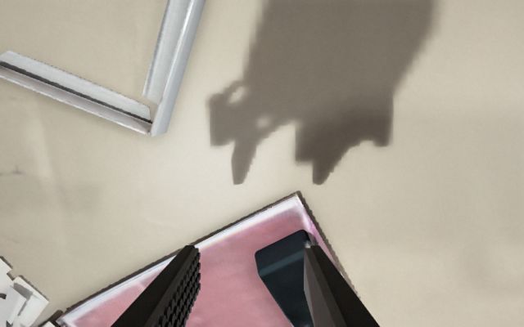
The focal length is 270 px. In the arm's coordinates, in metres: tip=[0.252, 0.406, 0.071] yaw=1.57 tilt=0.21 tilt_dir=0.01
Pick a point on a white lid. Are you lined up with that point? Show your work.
White lid: pixel (22, 74)
Where the gripper would land: (256, 197)
Offset right in the picture ≈ -0.151 m
Offset up in the picture ≈ 0.087 m
Picture right, in the arm's axes = (cos(yaw), sin(yaw)) = (cos(1.57), sin(1.57)) = (0.001, 1.000)
Picture up, in the arm's axes = (-sin(yaw), cos(yaw)) = (-1.000, 0.001)
Move = offset right × picture right + offset up × picture up = -0.151 × (0.001, 1.000) + 0.087 × (-1.000, 0.001) = (-0.087, -0.151) m
Goal = tip + move = (0.252, 0.406) + (-0.087, -0.151) = (0.165, 0.255) m
Length of the move = √((-0.087)² + (-0.151)²) = 0.174 m
Lined up (within 0.02 m)? 0.174 ≥ 0.02, so no
